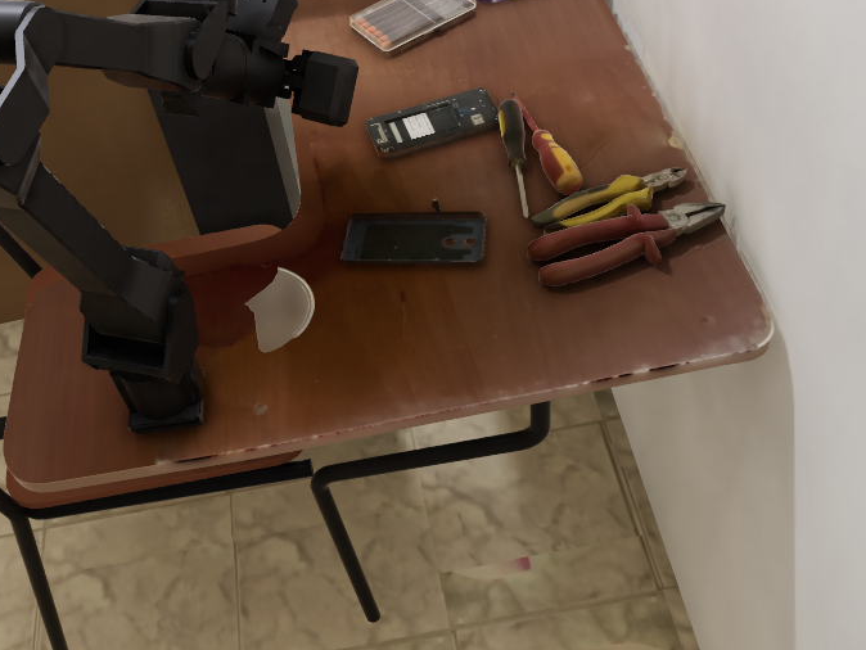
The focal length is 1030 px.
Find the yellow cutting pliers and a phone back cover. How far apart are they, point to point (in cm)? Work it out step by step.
Yellow cutting pliers: at (640, 198), depth: about 99.9 cm
Phone back cover: at (366, 238), depth: about 103.8 cm
Offset in the image plane: about 26.9 cm
Depth offset = 103.8 - 99.9 = 3.9 cm
Total distance = sqrt(offset in the image plane^2 + depth offset^2) = sqrt(26.9^2 + 3.9^2) = 27.2 cm
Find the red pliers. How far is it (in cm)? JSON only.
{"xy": [681, 219], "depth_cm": 97.0}
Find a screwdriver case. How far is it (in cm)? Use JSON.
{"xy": [413, 17], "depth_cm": 123.2}
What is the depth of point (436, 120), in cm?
113.3
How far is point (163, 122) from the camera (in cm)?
135.4
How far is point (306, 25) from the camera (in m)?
1.287
